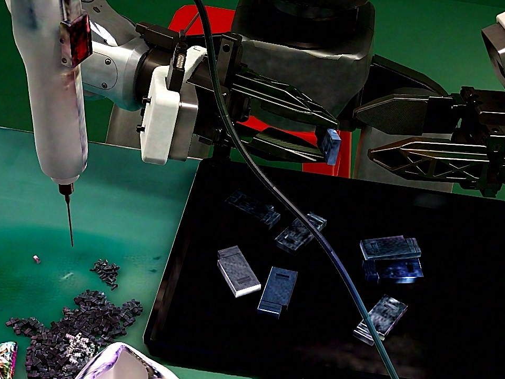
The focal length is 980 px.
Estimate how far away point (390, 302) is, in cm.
68.2
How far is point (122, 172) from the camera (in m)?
0.773
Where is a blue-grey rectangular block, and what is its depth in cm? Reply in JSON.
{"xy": [326, 141], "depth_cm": 66.3}
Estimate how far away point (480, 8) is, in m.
2.414
